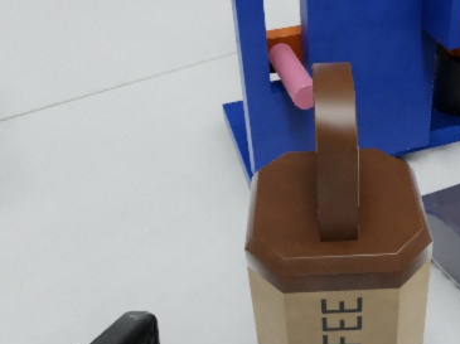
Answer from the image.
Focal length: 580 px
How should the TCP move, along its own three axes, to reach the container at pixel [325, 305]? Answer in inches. 0.0 inches to the left; 0.1 inches up; 0.3 inches forward
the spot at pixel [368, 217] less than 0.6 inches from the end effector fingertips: No
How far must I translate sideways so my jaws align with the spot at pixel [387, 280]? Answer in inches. 0.5 inches to the right
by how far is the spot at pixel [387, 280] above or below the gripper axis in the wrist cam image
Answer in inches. 0.4 inches up
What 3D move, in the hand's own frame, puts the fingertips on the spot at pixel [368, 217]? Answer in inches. 0.4 inches to the right; 0.8 inches up; 0.6 inches forward
